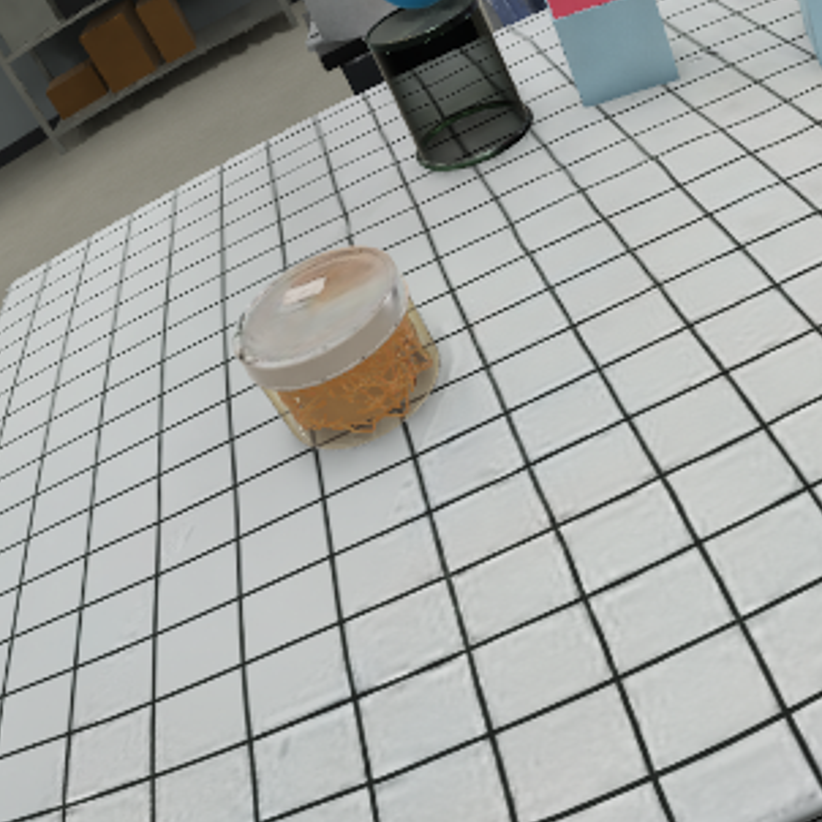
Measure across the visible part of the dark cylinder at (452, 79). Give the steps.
Actual size ~ 7.7 cm
Endpoints: (397, 104), (503, 58)
Size in pixels = sqrt((503 - 397)**2 + (104 - 58)**2) = 116 px
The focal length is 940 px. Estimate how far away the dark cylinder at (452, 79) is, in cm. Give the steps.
Depth = focal length * actual size / size in pixels = 940 * 7.7 / 116 = 62.4 cm
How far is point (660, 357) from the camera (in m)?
0.420
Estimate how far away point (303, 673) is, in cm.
37.5
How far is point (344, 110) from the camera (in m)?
0.794
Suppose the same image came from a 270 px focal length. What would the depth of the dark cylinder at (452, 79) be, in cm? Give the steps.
Depth = focal length * actual size / size in pixels = 270 * 7.7 / 116 = 17.9 cm
